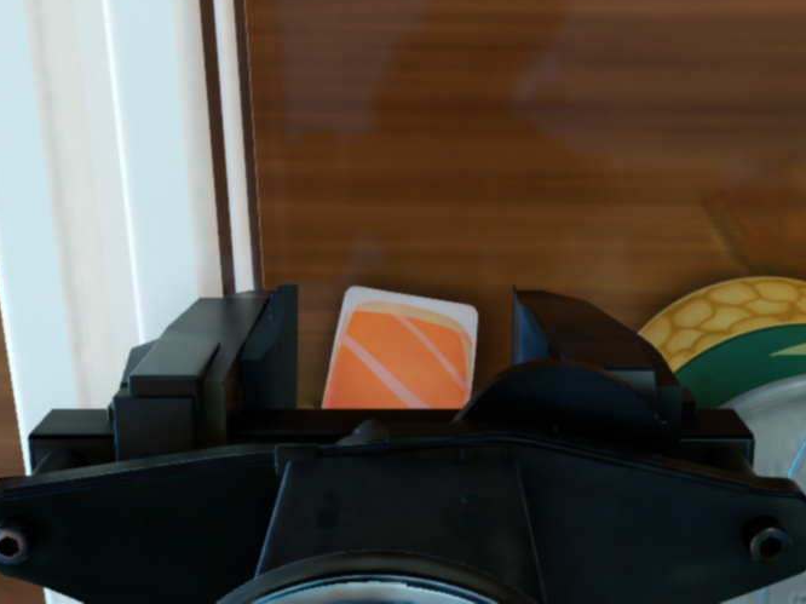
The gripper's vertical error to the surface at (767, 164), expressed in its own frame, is 3.0 cm up.
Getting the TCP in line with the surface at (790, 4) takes 7.2 cm to the right and 6.1 cm up.
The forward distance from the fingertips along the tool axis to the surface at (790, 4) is 2.1 cm.
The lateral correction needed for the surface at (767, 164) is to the right.
